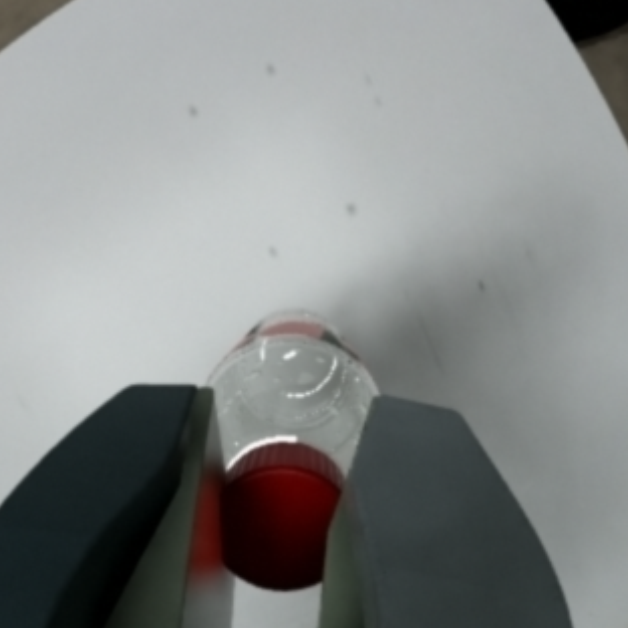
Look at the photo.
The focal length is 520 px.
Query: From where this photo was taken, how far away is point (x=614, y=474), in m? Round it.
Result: 0.36 meters.
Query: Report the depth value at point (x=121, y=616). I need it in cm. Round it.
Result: 6 centimeters.
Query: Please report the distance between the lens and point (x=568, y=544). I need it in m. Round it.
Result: 0.36 meters.
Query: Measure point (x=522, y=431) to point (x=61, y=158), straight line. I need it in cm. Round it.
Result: 38 centimeters.
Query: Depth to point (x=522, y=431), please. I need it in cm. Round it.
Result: 35 centimeters.
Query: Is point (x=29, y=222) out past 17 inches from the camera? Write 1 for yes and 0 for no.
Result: 0
